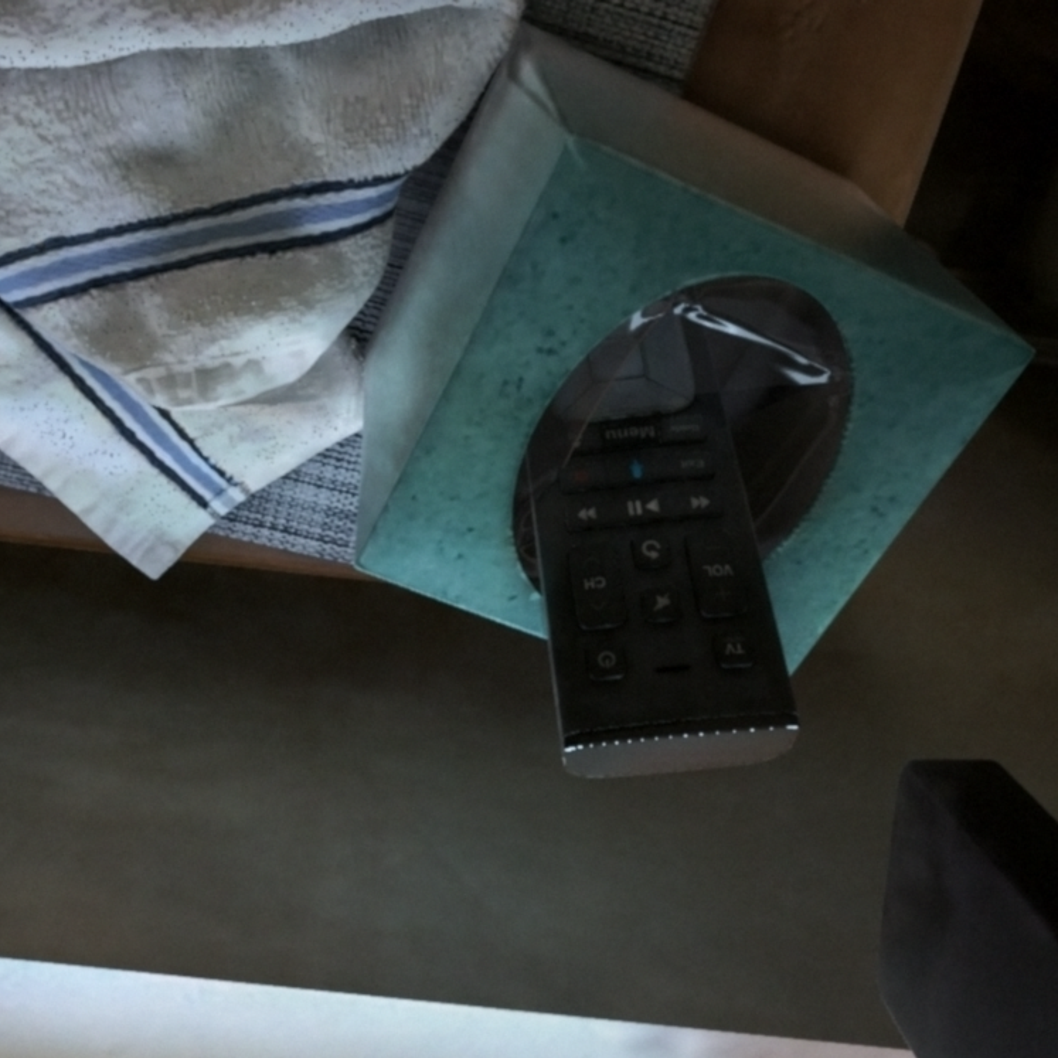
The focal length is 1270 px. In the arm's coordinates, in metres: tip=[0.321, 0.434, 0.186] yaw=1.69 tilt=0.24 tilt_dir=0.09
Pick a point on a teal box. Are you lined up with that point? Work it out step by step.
Teal box: pixel (459, 385)
Spot straight below the gripper: (389, 114)
Offset right in the image ≈ 0.016 m
Offset up in the image ≈ -0.034 m
Image right, in the arm's axes = (cos(yaw), sin(yaw)) = (cos(1.69), sin(1.69)) = (-0.119, 0.993)
Image up, in the arm's axes = (-sin(yaw), cos(yaw)) = (-0.993, -0.119)
Move = offset right × image right + offset up × image up = 0.016 × (-0.119, 0.993) + (-0.034) × (-0.993, -0.119) = (0.032, 0.020) m
New position = tip + move = (0.321, 0.434) + (0.032, 0.020) = (0.353, 0.454) m
Distance to move = √(0.032² + 0.020²) = 0.038 m
Lined up (within 0.02 m)? 0.038 ≥ 0.02, so no
